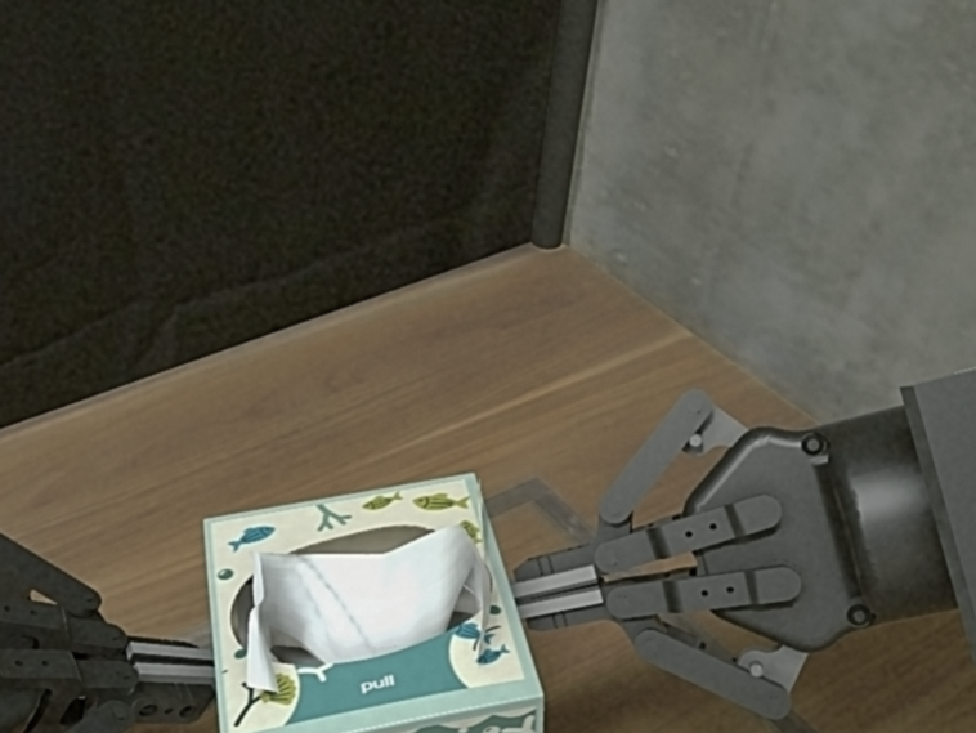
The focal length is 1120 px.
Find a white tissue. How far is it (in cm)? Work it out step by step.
Location: (298, 593)
Opposite edges: (248, 624), (490, 592)
Size in the image = sqrt((490 - 248)**2 + (624 - 592)**2) = 244 px
Real size ~ 8.3 cm
Distance = focal length * real size / size in the image = 1120 * 8.3 / 244 = 38.1 cm
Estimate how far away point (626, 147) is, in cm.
92.3
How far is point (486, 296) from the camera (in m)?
0.949
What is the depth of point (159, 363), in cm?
87.7
